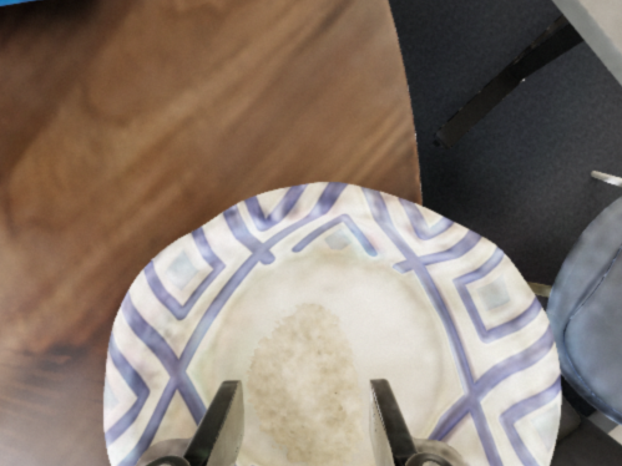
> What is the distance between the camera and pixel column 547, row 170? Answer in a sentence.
The distance from the camera to pixel column 547, row 170 comes out to 120.0 cm.
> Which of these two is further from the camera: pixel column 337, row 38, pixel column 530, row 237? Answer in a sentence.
Between pixel column 337, row 38 and pixel column 530, row 237, the greater distance from the camera belongs to pixel column 530, row 237.
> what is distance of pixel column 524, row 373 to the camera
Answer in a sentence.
From the lens, pixel column 524, row 373 is about 10.8 cm away.
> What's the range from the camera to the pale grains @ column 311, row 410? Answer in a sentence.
The image puts the pale grains @ column 311, row 410 at a depth of 13.6 cm.
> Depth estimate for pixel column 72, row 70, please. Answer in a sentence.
From the lens, pixel column 72, row 70 is about 13.6 cm away.
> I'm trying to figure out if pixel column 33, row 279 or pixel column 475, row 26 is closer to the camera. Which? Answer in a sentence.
Looking at pixel column 33, row 279 and pixel column 475, row 26, the camera sits closer to pixel column 33, row 279.
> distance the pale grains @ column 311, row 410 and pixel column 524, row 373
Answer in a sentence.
The actual distance between the pale grains @ column 311, row 410 and pixel column 524, row 373 is close to 8.1 cm.
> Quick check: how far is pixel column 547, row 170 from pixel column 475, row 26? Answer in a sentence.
The estimated distance from pixel column 475, row 26 to pixel column 547, row 170 is 57.3 cm.
